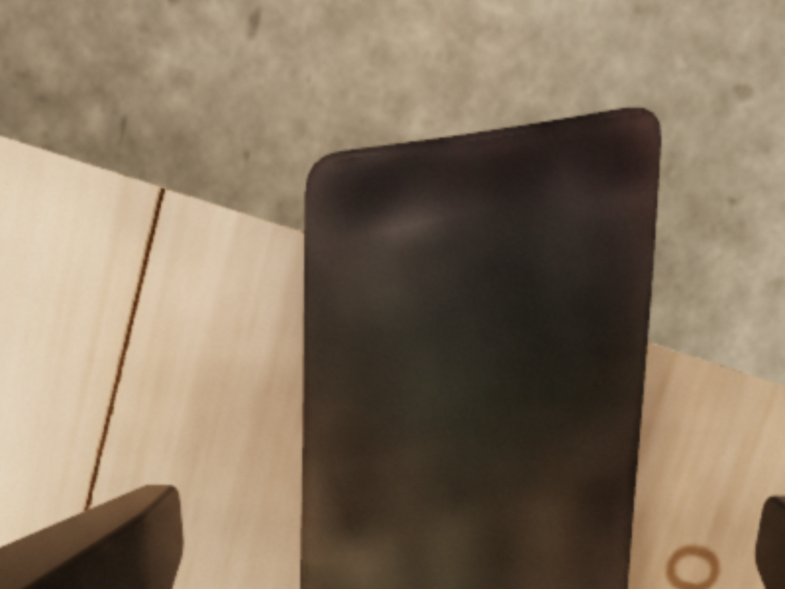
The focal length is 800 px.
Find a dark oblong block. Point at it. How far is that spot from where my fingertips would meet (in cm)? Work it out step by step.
Where the fingertips would meet: at (470, 527), depth ≈ 11.0 cm
Dark oblong block: at (517, 478), depth ≈ 11.5 cm
Ahead = object depth - fingertip depth = 11.5 - 11.0 = 0.5 cm
Right of the fingertips ≈ 0.7 cm
Down from the fingertips ≈ -0.6 cm
Distance = sqrt(ahead^2 + right^2 + down^2) = sqrt(0.5^2 + 0.7^2 + (-0.6)^2) = 1.0 cm
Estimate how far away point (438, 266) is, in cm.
11.0
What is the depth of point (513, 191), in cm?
10.8
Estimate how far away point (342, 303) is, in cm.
11.1
